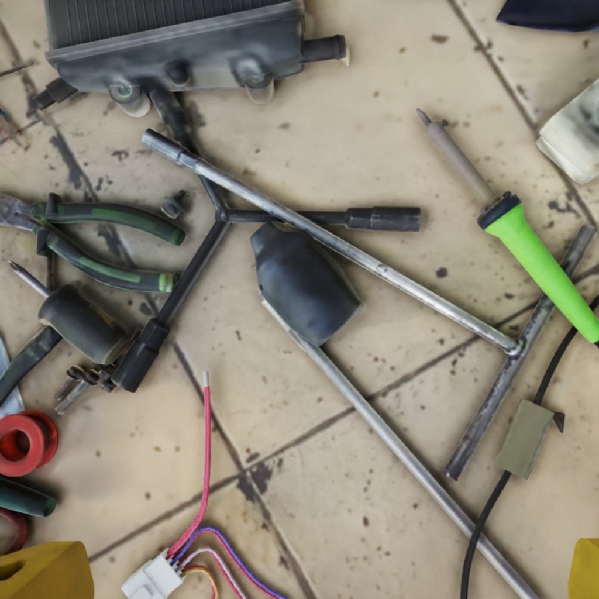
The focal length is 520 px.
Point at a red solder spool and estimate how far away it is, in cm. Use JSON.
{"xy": [36, 429], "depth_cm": 35.0}
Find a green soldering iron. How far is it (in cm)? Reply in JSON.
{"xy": [496, 220], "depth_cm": 34.1}
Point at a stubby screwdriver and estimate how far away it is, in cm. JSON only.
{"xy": [83, 329], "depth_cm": 34.5}
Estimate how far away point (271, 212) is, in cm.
35.6
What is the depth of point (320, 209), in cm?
37.4
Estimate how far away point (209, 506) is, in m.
0.361
